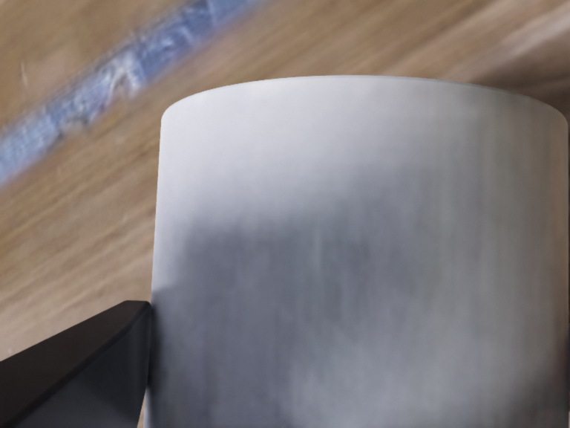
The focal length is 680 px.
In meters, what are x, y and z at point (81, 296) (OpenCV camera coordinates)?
(-0.082, 0.033, 0.272)

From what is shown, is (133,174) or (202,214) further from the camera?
(133,174)

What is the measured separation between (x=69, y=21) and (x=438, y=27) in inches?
6.59

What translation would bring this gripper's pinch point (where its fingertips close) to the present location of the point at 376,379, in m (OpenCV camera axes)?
(0.001, 0.000, -0.027)

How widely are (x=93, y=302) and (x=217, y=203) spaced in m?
0.191

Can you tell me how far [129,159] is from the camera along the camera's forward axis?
27.2 centimetres

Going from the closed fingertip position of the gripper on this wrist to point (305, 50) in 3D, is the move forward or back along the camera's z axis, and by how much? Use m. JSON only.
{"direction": "forward", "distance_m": 0.132}

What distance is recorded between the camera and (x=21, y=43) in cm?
31.1

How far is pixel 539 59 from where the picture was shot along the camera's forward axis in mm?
205

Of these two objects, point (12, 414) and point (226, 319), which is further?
point (226, 319)

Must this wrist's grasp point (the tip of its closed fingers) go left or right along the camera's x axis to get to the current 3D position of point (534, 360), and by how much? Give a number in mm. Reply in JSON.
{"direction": "right", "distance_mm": 24}

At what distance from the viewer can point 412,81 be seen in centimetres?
8.8

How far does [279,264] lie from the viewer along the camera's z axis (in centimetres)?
8.8

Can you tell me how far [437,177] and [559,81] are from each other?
0.135 meters

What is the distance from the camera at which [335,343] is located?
0.277ft

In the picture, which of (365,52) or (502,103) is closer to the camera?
(502,103)

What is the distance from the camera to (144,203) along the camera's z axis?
265 millimetres

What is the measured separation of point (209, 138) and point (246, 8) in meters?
0.175

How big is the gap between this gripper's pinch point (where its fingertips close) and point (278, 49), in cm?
16.0

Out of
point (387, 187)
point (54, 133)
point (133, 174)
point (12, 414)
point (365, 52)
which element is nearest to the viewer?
point (12, 414)

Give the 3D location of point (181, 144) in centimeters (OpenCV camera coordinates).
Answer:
(-1.6, -1.0, 10.2)

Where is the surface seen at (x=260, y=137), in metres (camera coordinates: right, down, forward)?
(-0.003, -0.010, 0.091)

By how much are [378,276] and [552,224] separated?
0.098 ft

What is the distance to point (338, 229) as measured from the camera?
0.282 feet

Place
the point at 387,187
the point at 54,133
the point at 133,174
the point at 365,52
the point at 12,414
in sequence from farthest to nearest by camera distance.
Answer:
the point at 54,133
the point at 133,174
the point at 365,52
the point at 387,187
the point at 12,414

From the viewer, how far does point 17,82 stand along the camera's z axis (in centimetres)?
30.9

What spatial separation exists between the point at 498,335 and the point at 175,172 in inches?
2.04
